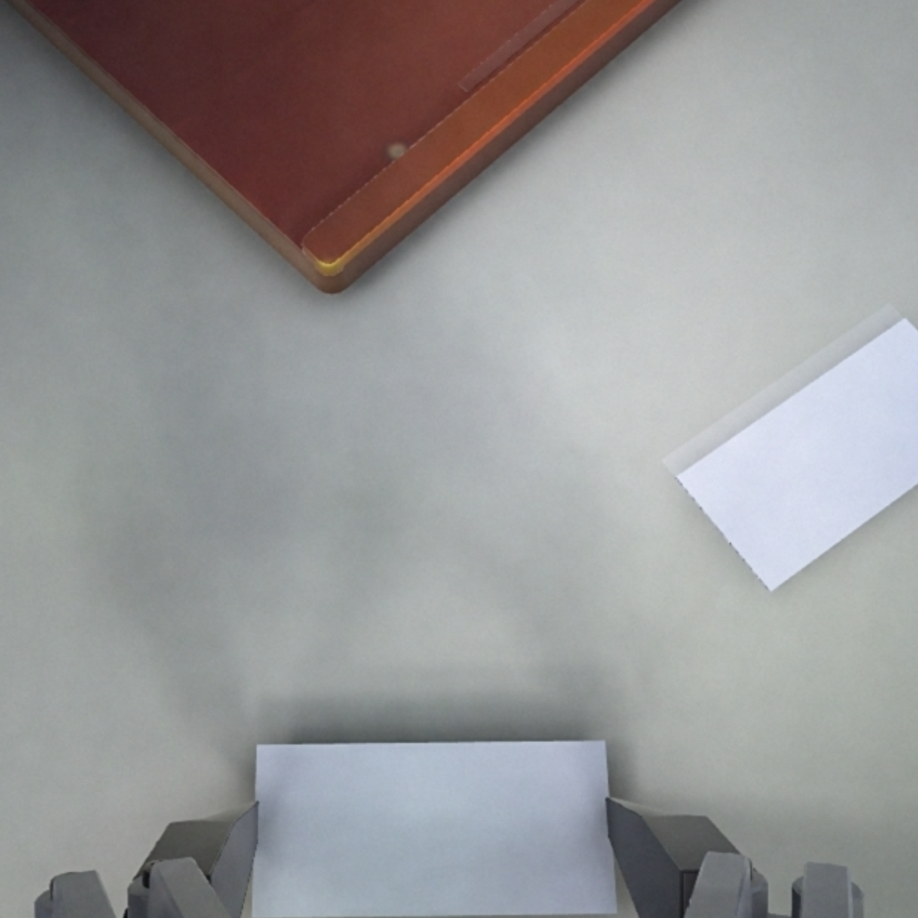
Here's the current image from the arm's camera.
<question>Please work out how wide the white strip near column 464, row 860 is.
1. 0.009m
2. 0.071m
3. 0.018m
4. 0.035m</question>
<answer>4</answer>
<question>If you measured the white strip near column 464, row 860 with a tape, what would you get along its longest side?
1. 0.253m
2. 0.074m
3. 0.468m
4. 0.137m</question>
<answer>2</answer>
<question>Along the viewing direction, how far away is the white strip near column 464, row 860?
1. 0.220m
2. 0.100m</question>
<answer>1</answer>
